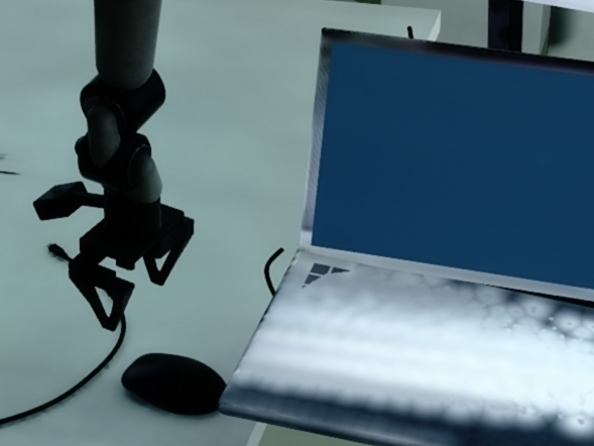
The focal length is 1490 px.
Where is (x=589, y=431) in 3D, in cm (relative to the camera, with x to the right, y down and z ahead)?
(26.4, 18.8, 133.5)

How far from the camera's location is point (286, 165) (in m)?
2.02

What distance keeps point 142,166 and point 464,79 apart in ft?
1.06

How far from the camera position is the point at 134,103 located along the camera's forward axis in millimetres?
1380

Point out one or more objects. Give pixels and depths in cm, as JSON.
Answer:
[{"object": "black computer mouse", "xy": [150, 371], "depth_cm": 159.0}, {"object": "laptop", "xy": [408, 198], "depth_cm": 150.2}]

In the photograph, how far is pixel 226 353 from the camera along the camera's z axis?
65.44 inches

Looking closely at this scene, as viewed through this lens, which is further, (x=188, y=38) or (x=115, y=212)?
(x=188, y=38)

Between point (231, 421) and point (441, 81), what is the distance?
0.42m

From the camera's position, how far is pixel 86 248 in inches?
58.42

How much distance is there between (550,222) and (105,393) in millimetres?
511

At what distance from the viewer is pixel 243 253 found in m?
1.84

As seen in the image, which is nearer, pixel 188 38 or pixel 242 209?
pixel 242 209

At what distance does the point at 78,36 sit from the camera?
238.0cm

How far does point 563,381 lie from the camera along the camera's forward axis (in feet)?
4.57

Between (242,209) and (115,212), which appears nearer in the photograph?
(115,212)

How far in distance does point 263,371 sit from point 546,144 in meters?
0.35

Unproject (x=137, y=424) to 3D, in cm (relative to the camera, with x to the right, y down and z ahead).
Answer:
(-16.7, 21.0, 156.0)

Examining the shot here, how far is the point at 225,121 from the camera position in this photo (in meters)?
2.13
